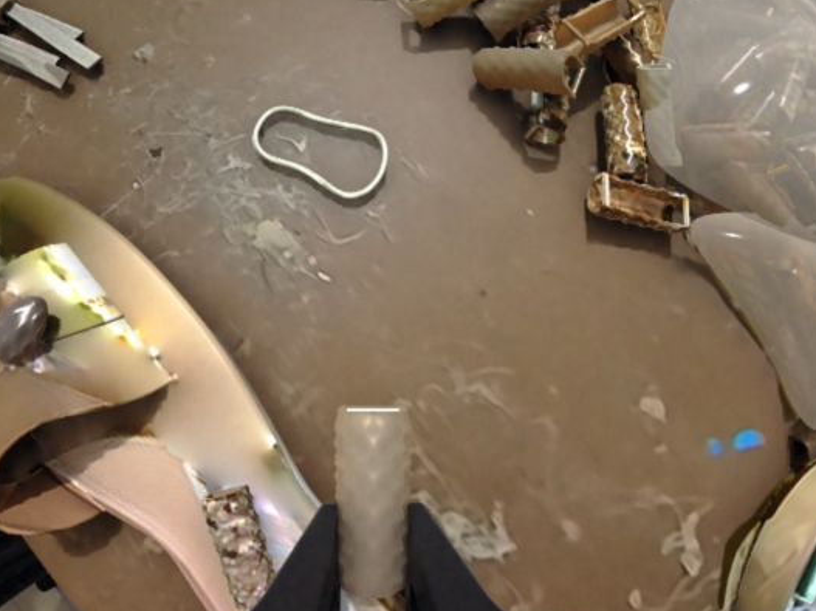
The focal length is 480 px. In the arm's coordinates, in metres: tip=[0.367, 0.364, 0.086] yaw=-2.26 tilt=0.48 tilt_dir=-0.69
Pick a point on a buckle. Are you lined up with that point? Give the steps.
Buckle: pixel (603, 17)
Spot straight below the gripper: (370, 462)
Gap right in the image: about 0.081 m
Gap up in the image: about 0.153 m
Image right, in the arm's axes = (cos(yaw), sin(yaw)) = (cos(-2.26), sin(-2.26)) = (-0.636, -0.772)
Image up, in the arm's axes = (-sin(yaw), cos(yaw)) = (0.772, -0.636)
Move = gap right * image right + gap up * image up = 0.081 * (-0.636, -0.772) + 0.153 * (0.772, -0.636) = (0.067, -0.160) m
Target = tip + move = (0.367, 0.364) + (0.067, -0.160) = (0.434, 0.204) m
Distance to move = sqrt(0.067^2 + (-0.160)^2) = 0.173 m
Lined up (within 0.02 m)? 0.173 >= 0.02, so no
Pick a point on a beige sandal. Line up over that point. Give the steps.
Beige sandal: pixel (17, 350)
Spot straight below the gripper: (370, 462)
Gap right in the image: about -0.092 m
Gap up in the image: about 0.036 m
Image right, in the arm's axes = (cos(yaw), sin(yaw)) = (cos(-2.26), sin(-2.26)) = (-0.636, -0.772)
Image up, in the arm's axes = (-sin(yaw), cos(yaw)) = (0.772, -0.636)
Move = gap right * image right + gap up * image up = -0.092 * (-0.636, -0.772) + 0.036 * (0.772, -0.636) = (0.086, 0.048) m
Target = tip + move = (0.367, 0.364) + (0.086, 0.048) = (0.453, 0.412) m
Distance to move = sqrt(0.086^2 + 0.048^2) = 0.098 m
Lined up to begin with (within 0.02 m)? 0.098 >= 0.02, so no
